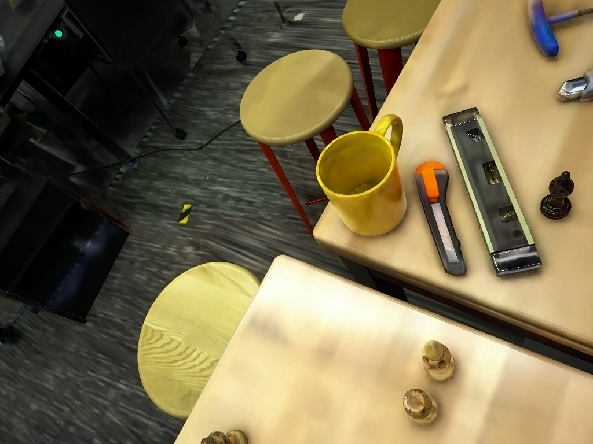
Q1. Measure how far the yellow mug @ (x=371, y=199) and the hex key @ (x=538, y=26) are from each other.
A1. 0.347 m

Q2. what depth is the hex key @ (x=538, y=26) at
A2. 0.537 m

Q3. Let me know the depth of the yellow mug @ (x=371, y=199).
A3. 0.428 m

